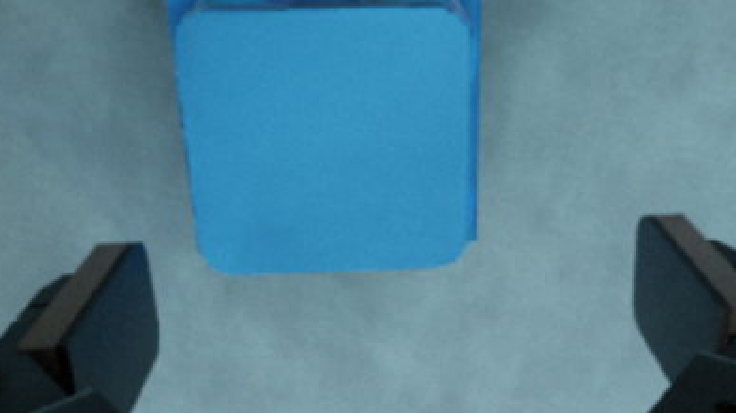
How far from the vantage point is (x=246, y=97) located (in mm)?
155

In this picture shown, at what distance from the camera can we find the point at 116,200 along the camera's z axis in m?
0.228

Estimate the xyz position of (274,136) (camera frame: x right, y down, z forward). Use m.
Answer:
(-0.017, -0.013, 0.158)

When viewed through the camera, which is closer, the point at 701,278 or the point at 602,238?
the point at 701,278

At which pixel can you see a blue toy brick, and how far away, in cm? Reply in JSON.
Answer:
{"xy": [285, 157], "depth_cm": 16.0}

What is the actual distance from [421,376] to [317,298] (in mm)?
41

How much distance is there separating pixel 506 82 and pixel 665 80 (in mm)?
42

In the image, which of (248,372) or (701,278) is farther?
(248,372)

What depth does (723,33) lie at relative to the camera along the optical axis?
8.19 inches

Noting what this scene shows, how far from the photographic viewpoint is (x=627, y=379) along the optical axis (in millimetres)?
253

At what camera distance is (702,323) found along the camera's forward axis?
11.5 centimetres

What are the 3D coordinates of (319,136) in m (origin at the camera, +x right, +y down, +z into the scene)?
(-0.009, -0.013, 0.158)

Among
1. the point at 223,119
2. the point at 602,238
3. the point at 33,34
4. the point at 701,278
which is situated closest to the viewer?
the point at 701,278

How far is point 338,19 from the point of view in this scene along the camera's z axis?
0.489ft

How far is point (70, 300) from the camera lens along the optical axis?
0.404ft

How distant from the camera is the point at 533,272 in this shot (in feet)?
0.779

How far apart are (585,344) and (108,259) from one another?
0.157 m

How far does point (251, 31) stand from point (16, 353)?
69mm
